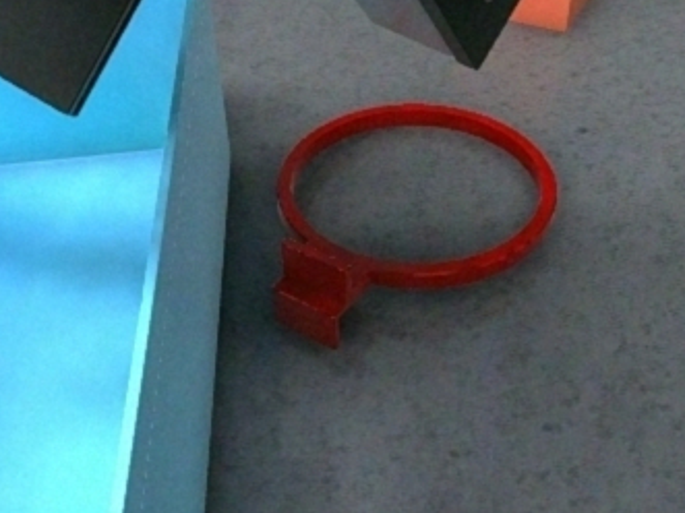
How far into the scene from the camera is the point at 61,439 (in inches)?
11.07

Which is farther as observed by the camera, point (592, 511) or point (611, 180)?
point (611, 180)

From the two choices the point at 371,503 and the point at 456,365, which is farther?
the point at 456,365

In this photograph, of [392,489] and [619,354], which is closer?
[392,489]

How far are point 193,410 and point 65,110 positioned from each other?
95 millimetres

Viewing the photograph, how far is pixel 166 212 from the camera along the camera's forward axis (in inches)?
8.15

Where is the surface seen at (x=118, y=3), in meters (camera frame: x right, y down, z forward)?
(-0.054, -0.061, 0.200)

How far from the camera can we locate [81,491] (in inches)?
10.51

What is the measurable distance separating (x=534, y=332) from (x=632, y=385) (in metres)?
0.038

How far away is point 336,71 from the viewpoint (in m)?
0.416

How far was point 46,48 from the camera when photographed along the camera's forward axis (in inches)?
7.81

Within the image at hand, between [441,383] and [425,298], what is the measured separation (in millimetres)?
39

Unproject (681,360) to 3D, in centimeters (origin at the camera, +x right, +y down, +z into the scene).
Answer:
(11.6, 3.6, 28.6)

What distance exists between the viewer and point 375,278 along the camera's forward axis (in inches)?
11.85

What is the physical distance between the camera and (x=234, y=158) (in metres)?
0.379

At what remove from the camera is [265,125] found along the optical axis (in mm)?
393

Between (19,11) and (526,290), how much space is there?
0.654 ft
